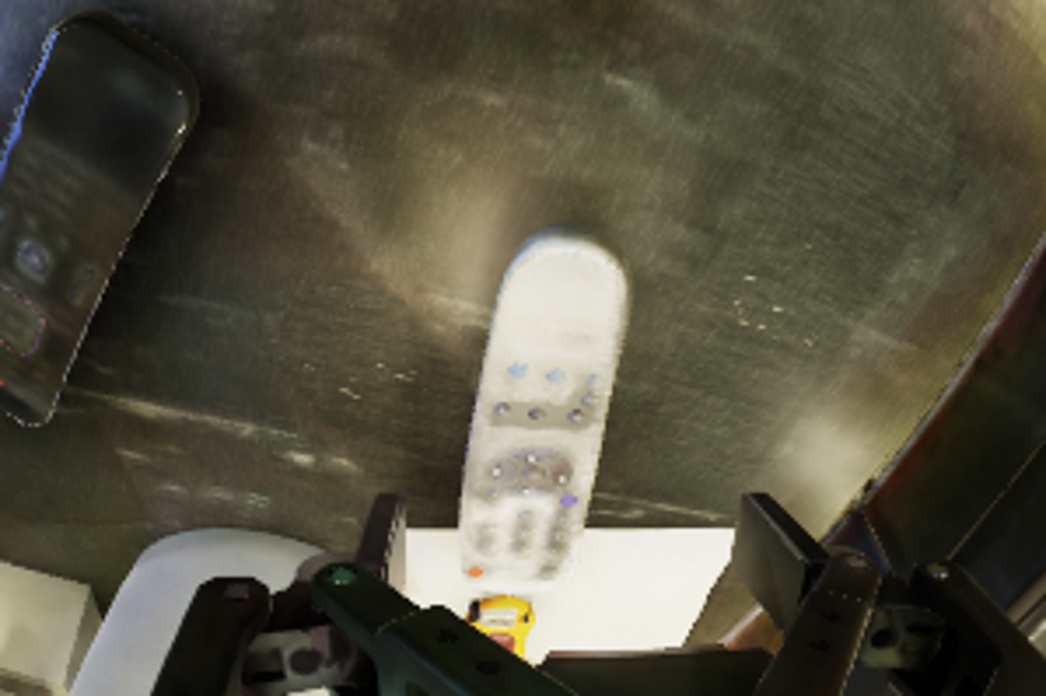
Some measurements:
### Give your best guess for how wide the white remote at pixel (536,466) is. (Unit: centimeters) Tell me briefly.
Maybe 4.3 cm.

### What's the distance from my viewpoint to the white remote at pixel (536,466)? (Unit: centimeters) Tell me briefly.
22.3 cm, roughly.

